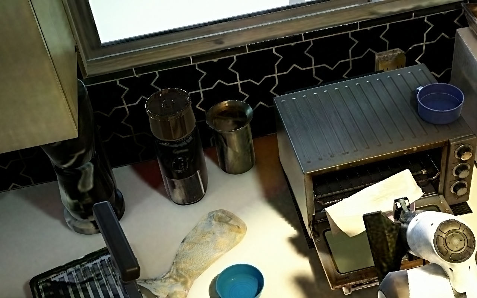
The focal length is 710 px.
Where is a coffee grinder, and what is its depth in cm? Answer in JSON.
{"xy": [164, 120], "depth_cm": 182.1}
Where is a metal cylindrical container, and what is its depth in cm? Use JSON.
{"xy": [236, 136], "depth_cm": 191.8}
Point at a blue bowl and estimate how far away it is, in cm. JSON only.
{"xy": [449, 105], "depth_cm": 170.7}
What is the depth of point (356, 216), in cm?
152.3
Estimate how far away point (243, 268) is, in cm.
173.1
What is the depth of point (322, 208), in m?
1.79
